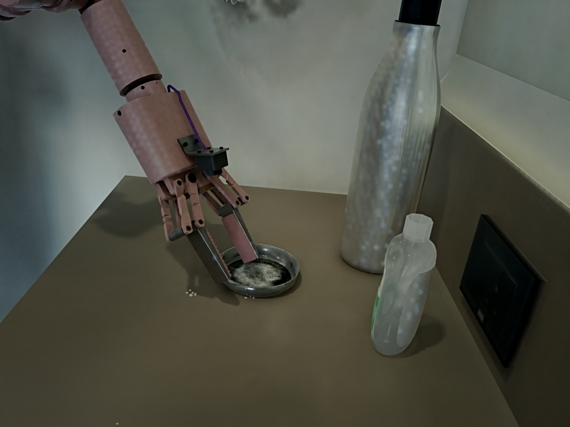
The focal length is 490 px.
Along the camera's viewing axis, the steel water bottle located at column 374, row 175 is 551 millimeters out.
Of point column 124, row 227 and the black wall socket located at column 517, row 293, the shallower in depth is the black wall socket located at column 517, row 293.
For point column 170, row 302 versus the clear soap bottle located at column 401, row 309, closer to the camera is the clear soap bottle located at column 401, row 309.
